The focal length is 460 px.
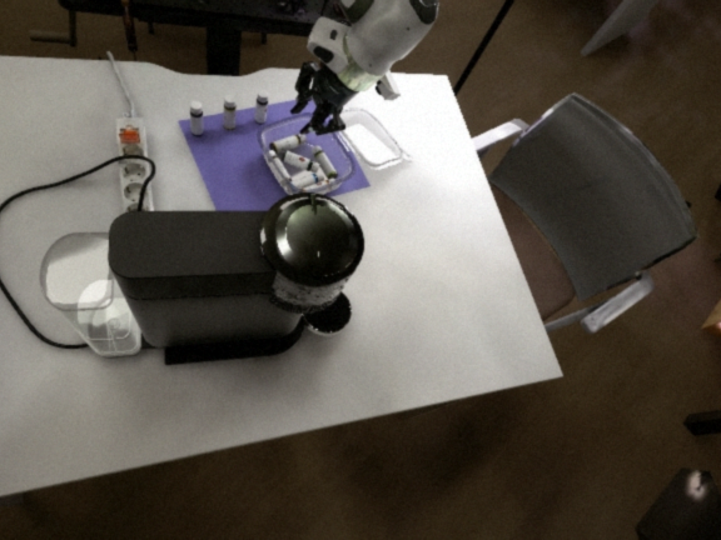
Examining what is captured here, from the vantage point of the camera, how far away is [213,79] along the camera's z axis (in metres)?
1.005

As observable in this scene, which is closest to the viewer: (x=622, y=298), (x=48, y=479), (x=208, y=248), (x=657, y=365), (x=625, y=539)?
(x=208, y=248)

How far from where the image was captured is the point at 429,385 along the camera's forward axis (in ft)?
2.784

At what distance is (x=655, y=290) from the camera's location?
7.010 feet

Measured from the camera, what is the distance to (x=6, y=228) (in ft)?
2.481

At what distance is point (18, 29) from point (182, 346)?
1821mm

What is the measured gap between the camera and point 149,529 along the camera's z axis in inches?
48.96

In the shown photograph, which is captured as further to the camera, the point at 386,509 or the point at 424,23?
the point at 386,509

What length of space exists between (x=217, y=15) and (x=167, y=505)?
4.181 ft

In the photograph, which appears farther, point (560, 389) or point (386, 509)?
point (560, 389)

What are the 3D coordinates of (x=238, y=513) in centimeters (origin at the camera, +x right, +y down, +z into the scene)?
(-35.0, 69.6, 131.8)

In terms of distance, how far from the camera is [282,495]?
1.367 metres

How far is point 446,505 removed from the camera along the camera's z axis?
1.487m

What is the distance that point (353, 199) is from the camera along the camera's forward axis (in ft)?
3.198

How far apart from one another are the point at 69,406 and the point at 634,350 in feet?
6.667

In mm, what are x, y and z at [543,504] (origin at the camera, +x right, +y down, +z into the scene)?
(618, 792, 1578)

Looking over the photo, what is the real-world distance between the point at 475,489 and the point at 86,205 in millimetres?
1402
